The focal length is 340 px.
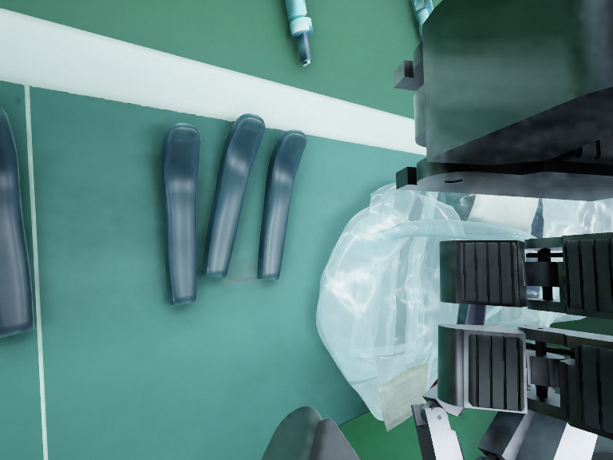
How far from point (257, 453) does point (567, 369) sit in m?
0.286

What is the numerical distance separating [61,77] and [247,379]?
0.847 ft

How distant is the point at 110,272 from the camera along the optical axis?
0.761 feet

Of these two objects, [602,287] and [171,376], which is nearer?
[602,287]

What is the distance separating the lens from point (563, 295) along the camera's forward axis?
0.110m

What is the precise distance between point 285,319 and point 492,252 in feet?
0.748

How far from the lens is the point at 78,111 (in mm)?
218

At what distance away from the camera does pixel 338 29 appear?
35.0 centimetres

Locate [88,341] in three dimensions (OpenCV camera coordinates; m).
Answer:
(-0.143, 0.073, 0.226)

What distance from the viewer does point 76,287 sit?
8.69 inches

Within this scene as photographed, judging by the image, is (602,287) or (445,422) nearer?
(602,287)

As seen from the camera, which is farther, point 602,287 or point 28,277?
point 28,277

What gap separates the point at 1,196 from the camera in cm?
18.9

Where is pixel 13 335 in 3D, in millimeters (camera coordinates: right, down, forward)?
(-173, 62, 203)

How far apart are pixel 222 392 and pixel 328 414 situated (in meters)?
0.128

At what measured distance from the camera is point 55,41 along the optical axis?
0.209 m

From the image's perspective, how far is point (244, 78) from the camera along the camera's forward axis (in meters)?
0.283
